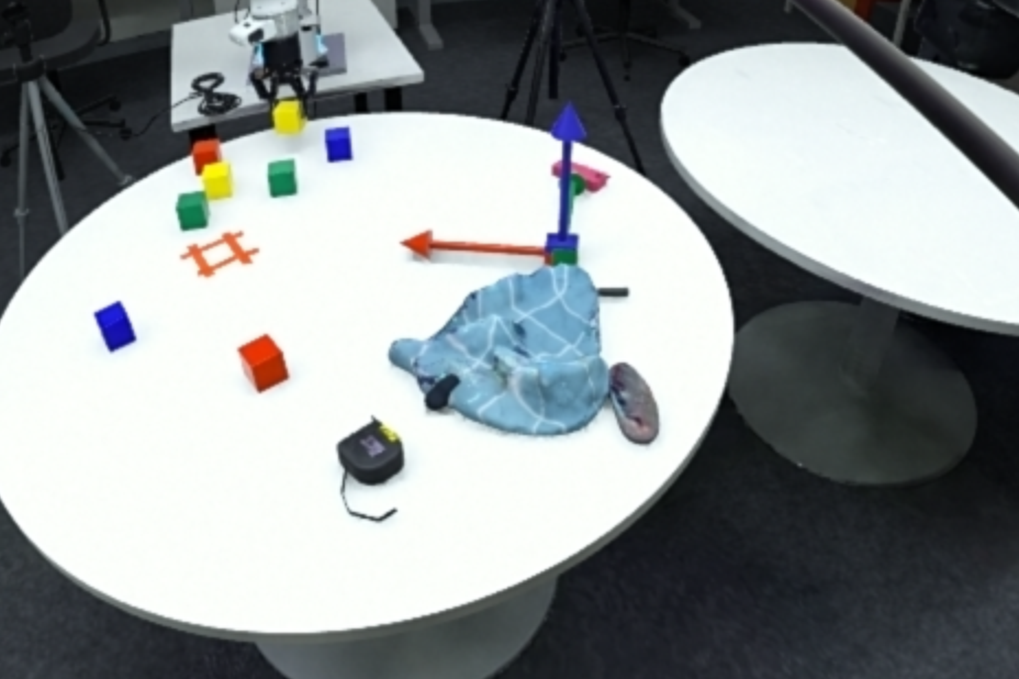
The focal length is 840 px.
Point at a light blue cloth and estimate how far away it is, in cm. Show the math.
Position in the image: (550, 317)
Edges: (408, 371), (601, 343)
Apparent span = √((601 − 408)² + (371 − 343)²) = 195 px
True span ≈ 26.1 cm
Distance from the camera = focal length × true span / apparent span = 840 × 26.1 / 195 = 112.4 cm
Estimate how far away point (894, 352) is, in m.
2.315
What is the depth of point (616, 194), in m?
1.467
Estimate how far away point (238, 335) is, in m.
1.127
